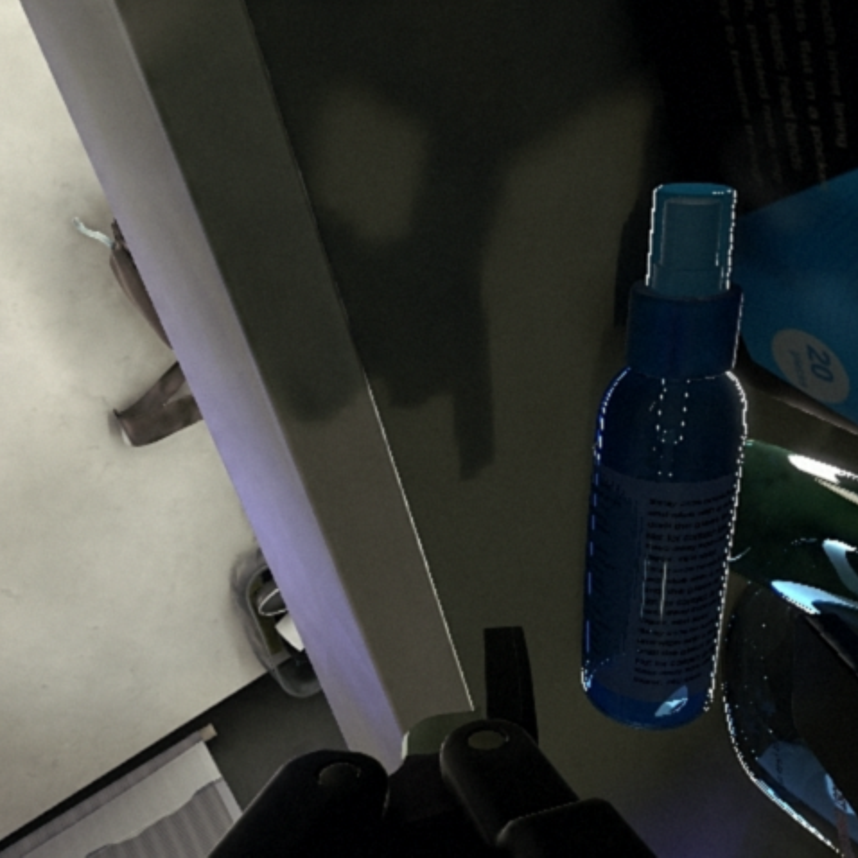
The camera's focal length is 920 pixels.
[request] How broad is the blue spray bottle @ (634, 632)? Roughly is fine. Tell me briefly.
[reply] roughly 0.03 m
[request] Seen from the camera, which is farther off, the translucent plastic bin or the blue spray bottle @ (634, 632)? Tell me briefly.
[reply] It's the translucent plastic bin.
